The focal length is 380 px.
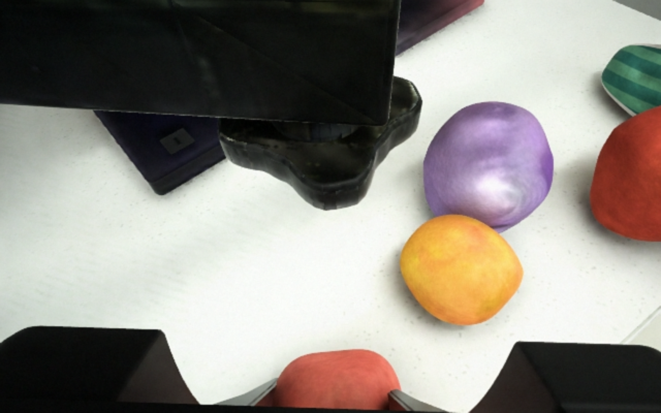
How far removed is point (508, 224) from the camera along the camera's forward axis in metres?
0.195

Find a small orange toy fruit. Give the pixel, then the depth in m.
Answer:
(444, 259), 0.171 m

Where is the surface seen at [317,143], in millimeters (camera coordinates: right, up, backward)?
(-3, 13, -76)

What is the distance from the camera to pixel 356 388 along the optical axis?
119 mm

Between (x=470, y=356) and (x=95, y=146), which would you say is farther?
(x=95, y=146)

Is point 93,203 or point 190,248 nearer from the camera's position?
point 190,248

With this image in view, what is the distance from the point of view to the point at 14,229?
24.0cm

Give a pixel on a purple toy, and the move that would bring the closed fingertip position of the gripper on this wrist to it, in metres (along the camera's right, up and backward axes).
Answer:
(488, 157), offset (0.076, 0.096, -0.028)

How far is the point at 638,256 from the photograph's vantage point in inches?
8.29

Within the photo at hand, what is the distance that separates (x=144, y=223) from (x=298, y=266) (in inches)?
4.11

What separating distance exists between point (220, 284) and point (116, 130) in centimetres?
14.1

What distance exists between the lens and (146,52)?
0.062m

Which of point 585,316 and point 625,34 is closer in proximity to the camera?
point 585,316

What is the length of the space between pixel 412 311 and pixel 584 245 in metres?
0.108

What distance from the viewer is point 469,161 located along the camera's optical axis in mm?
183

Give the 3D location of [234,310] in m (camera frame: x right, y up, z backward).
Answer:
(-0.051, -0.055, -0.203)

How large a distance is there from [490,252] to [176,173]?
189 millimetres

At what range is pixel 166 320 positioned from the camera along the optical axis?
0.201m

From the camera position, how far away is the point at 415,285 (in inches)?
7.03
